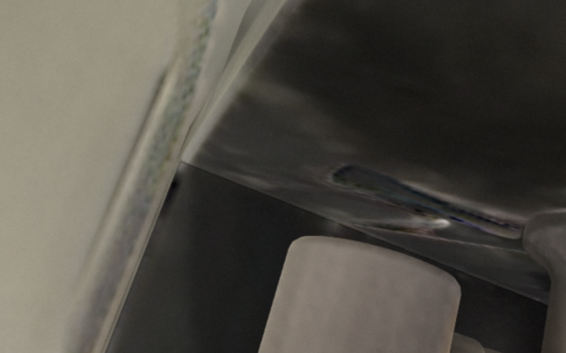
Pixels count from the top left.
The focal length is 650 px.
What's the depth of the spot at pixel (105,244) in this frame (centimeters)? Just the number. 21.1
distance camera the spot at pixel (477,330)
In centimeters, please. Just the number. 22.2
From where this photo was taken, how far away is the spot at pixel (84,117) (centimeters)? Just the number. 21.8
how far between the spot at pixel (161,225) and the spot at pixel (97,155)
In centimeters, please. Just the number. 3.8
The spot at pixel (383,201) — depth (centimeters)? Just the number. 18.2
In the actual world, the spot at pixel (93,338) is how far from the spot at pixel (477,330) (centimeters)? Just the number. 12.6
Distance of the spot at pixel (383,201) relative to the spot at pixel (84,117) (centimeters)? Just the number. 10.4
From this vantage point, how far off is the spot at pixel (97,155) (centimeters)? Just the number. 21.6
